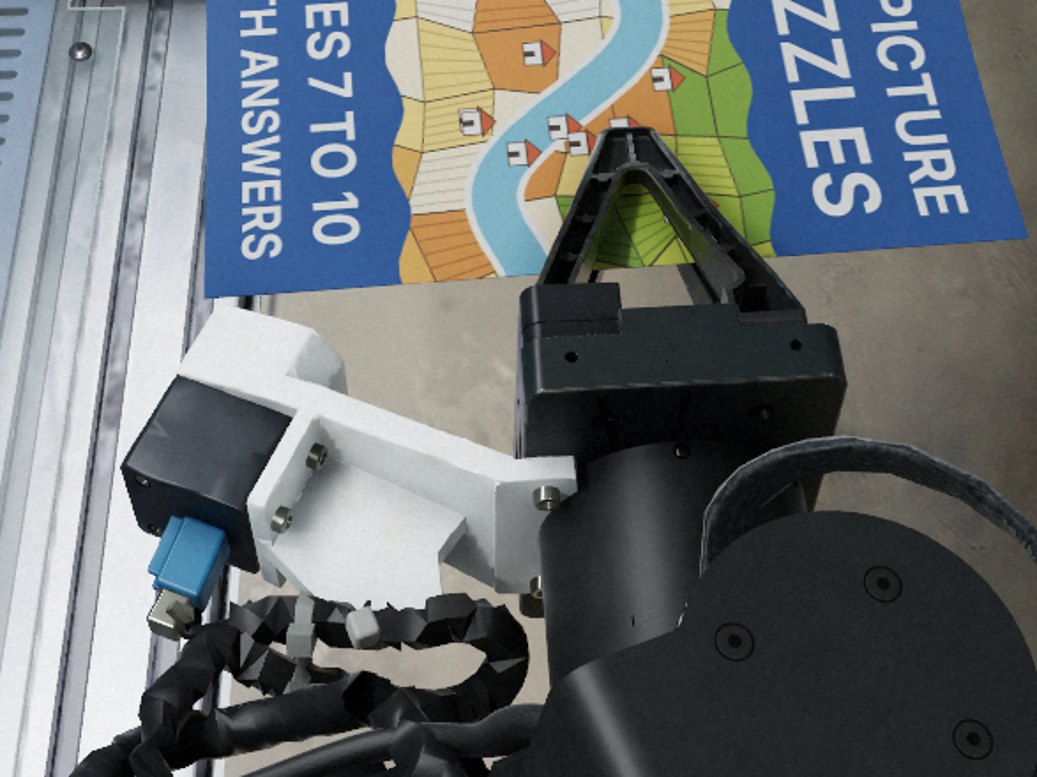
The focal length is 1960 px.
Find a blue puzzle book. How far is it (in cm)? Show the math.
Position in the image: (363, 90)
Edges: (206, 65), (960, 9)
Span in pixels = √((960 - 206)² + (65 - 9)²) = 756 px
Physical span ≈ 19.4 cm
Distance = focal length × physical span / span in pixels = 1960 × 19.4 / 756 = 50.3 cm
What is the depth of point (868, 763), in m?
0.29
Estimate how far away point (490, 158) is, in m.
0.48
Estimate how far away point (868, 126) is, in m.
0.49
